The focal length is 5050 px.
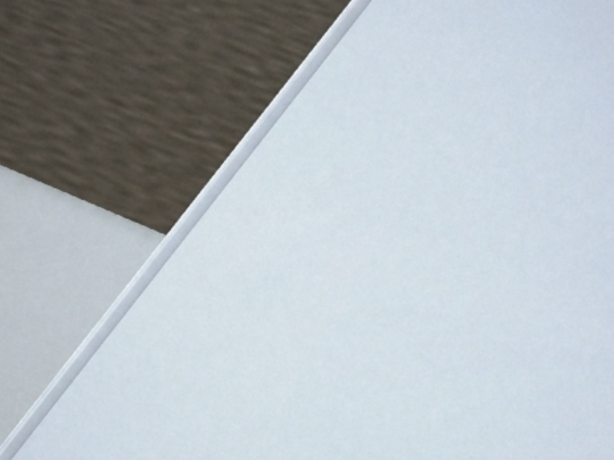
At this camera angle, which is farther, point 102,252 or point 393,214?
point 102,252

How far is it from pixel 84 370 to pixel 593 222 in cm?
6.2

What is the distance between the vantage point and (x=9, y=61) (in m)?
2.075

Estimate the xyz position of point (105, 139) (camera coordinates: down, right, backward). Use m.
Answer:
(-0.036, -0.081, -2.042)

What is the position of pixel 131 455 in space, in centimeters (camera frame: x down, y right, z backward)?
(2.6, -2.0, -57.7)

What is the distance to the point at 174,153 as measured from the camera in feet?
6.668

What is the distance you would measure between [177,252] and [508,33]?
0.163ft

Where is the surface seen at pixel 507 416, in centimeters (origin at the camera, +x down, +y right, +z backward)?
(2.1, 2.3, -57.3)

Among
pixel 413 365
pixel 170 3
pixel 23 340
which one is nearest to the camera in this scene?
pixel 413 365

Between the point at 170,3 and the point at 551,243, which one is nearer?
the point at 551,243

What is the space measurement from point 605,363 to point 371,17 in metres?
0.062

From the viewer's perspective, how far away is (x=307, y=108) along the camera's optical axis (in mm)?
606

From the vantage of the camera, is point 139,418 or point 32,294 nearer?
point 139,418

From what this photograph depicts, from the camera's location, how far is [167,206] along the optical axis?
201.5 centimetres

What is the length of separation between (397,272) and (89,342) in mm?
37

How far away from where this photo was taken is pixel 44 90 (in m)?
2.063

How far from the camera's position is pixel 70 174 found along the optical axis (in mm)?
2033

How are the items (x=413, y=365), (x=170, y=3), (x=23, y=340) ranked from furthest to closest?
(x=170, y=3) > (x=23, y=340) > (x=413, y=365)

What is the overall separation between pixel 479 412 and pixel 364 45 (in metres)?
0.058

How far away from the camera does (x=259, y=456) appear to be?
57.4 cm

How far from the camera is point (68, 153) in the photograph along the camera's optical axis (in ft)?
6.692

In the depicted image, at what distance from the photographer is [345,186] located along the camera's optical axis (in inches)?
23.53
